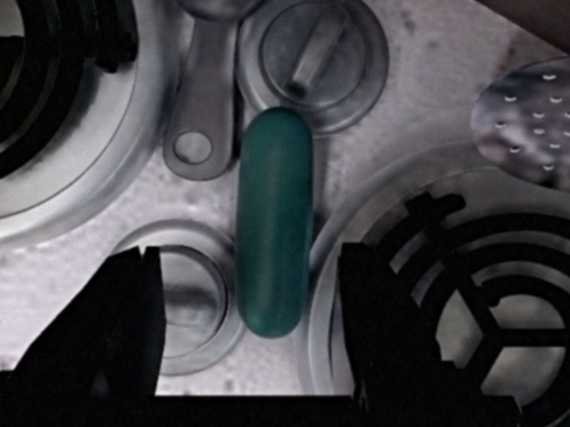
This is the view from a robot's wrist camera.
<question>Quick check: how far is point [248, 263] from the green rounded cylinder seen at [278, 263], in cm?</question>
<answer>0.9 centimeters.</answer>
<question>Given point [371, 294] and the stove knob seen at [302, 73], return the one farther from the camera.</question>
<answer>The stove knob seen at [302, 73].</answer>
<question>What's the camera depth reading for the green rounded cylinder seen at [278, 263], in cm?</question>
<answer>13.8 centimeters.</answer>
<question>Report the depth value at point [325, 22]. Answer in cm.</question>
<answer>14.2 centimeters.</answer>
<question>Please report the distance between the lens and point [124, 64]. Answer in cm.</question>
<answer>15.3 centimeters.</answer>
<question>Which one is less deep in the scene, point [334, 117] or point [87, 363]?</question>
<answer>Point [87, 363].</answer>
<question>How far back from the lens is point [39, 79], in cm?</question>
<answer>14.2 centimeters.</answer>
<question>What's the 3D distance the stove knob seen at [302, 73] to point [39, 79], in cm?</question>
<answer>8.3 centimeters.</answer>
